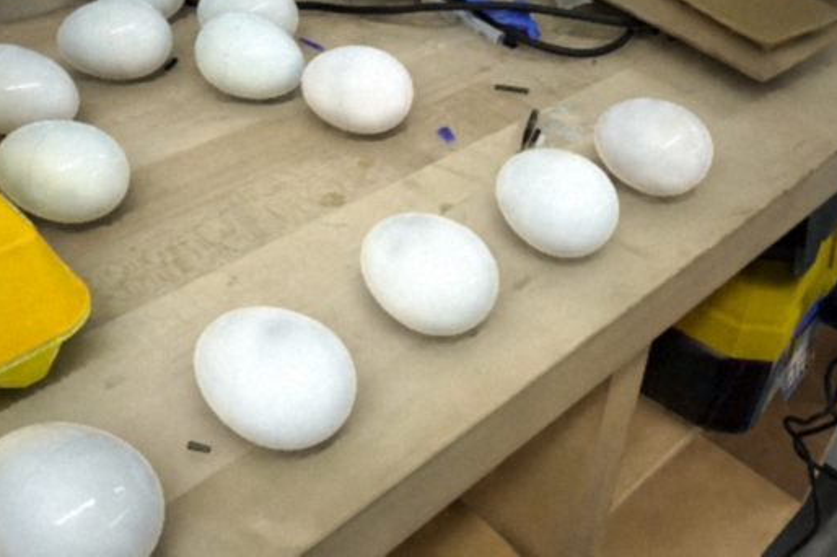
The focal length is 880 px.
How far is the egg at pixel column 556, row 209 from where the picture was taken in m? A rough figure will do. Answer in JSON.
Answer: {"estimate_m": 0.37}
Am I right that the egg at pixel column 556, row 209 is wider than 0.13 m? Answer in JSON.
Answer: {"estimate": false}
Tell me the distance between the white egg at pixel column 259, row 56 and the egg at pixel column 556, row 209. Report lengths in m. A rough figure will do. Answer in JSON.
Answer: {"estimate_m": 0.20}
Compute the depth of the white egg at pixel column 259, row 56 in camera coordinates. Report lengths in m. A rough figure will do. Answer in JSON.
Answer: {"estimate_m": 0.47}
